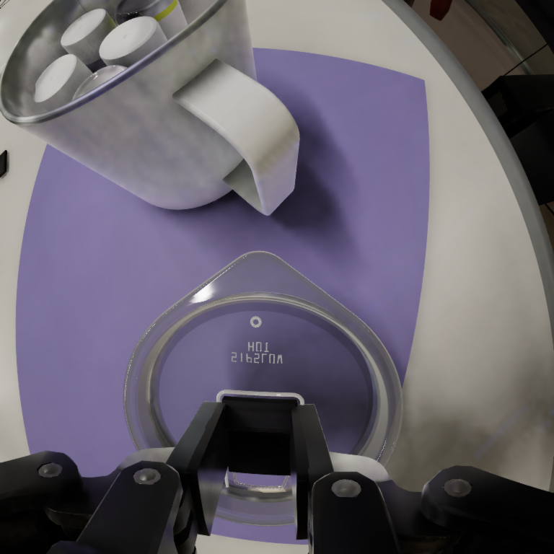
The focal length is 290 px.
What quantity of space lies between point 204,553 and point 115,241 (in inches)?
9.31

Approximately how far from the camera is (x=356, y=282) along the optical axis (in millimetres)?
140

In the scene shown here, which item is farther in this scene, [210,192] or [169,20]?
[210,192]

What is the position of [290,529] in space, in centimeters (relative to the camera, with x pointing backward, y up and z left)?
(-13.8, -16.9, -0.9)

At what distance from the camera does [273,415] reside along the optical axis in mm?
77

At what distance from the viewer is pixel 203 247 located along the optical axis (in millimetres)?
143

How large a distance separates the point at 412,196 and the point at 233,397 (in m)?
0.133

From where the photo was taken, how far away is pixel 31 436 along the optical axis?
144 mm

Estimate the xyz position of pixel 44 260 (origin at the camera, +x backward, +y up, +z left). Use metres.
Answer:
(-0.145, 0.011, 0.154)

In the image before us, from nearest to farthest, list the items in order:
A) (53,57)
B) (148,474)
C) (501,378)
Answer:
(148,474) < (53,57) < (501,378)

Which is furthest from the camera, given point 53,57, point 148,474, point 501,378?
point 501,378

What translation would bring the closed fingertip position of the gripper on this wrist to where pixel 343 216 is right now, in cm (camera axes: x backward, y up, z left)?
(-6.0, 8.0, -3.9)

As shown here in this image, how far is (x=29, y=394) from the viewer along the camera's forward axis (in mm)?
144

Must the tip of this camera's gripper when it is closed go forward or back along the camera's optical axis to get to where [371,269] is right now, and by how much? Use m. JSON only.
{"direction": "forward", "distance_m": 0.059}

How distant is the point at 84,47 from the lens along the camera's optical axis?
2.46 inches

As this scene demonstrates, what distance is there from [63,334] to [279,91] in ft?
0.654

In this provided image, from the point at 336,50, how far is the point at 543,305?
22.7 cm

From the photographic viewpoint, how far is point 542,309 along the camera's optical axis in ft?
0.457

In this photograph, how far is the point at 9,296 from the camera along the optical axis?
14.8 cm

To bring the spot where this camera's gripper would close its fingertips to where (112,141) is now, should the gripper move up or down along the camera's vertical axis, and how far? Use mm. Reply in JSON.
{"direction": "up", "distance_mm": 86}

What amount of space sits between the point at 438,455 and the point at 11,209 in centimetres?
35.5

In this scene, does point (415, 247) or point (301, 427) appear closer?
point (301, 427)

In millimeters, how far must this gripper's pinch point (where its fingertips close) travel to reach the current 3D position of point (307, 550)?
164

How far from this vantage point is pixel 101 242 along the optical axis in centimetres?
14.4

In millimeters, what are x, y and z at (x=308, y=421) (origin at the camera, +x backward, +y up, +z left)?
(-69, -38, -8)

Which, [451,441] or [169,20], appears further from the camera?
[451,441]

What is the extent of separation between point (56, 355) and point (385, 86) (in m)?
0.273
